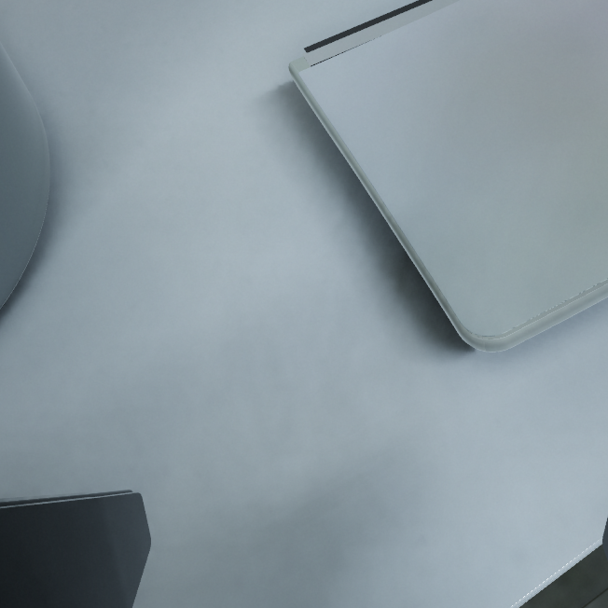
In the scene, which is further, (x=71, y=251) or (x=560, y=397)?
(x=71, y=251)

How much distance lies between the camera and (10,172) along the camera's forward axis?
20.1 cm

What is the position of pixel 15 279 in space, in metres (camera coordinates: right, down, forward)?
(-0.078, -0.006, 0.212)

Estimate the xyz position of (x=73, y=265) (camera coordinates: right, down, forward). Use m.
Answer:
(-0.065, -0.011, 0.219)

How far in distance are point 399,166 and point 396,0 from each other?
84 mm

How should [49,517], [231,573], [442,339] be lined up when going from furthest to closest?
[442,339] > [231,573] > [49,517]

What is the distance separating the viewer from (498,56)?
20.9cm

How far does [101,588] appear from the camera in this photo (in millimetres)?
101

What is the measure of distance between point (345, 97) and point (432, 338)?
6.9 centimetres

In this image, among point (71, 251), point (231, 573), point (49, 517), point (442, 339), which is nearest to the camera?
point (49, 517)

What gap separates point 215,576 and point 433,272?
0.297ft

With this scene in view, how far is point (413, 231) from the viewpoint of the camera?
189 mm

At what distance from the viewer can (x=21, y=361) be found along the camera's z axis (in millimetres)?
208

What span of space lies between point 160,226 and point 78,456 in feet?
0.225

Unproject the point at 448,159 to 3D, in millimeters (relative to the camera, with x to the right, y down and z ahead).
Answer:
(38, -38, 197)

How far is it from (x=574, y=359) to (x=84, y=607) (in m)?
0.143

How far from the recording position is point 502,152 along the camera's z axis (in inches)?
7.75

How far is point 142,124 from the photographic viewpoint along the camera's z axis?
0.238 metres

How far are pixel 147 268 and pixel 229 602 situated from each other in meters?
0.094

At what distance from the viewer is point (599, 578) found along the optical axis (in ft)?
3.126

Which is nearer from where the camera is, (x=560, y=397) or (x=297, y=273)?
(x=560, y=397)

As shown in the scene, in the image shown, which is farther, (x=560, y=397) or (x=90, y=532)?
(x=560, y=397)

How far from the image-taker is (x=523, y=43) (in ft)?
0.690
